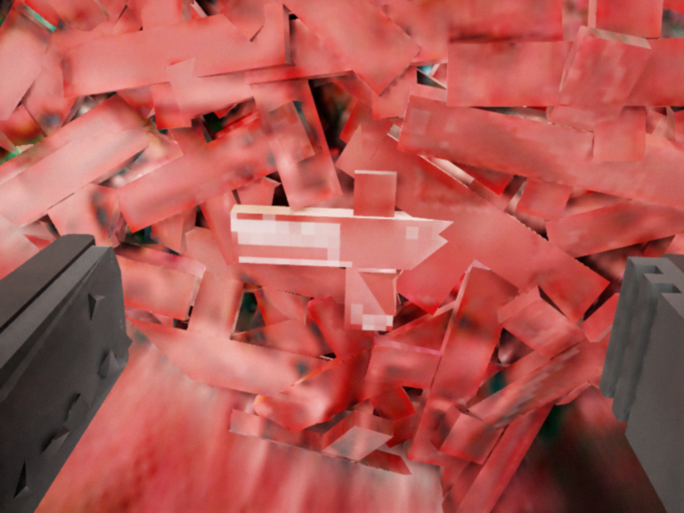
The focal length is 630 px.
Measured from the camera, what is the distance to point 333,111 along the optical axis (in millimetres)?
101

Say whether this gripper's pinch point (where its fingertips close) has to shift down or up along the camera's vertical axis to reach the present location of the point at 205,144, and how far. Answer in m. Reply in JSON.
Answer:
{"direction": "up", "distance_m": 0.023}

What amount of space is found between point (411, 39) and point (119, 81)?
0.046 meters

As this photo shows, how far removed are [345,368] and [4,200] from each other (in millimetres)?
67

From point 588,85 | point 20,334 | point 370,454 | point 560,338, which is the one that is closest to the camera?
point 20,334

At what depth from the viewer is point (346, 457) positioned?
0.368ft

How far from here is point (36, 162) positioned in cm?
11.1

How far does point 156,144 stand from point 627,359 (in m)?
0.080

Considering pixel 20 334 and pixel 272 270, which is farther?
pixel 272 270

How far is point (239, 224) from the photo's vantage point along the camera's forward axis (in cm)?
9.4

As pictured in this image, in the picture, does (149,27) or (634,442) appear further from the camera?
(149,27)

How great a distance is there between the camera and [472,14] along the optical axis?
0.079 meters

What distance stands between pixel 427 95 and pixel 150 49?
0.142 feet

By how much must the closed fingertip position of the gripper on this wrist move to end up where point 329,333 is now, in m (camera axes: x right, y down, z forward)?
(-0.005, 0.006, 0.035)

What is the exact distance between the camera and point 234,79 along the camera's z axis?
90 millimetres

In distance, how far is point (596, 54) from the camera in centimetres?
7.1

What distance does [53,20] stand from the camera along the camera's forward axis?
0.329ft

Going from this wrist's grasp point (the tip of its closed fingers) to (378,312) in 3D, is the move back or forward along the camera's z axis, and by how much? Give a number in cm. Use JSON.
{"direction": "forward", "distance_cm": 3.0}

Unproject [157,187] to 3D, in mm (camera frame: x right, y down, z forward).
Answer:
(-31, -12, 106)

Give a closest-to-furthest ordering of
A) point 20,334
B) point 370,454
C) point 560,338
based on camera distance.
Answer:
1. point 20,334
2. point 560,338
3. point 370,454

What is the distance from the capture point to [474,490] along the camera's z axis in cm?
11.3

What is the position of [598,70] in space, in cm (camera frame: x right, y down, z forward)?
(2.9, -2.1, 7.2)

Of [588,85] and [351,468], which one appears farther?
[351,468]

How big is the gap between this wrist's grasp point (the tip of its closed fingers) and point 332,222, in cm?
2.7

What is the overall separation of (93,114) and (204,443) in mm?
58

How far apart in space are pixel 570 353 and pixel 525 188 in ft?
0.092

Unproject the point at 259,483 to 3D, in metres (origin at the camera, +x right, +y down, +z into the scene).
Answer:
(-0.013, 0.036, 0.100)
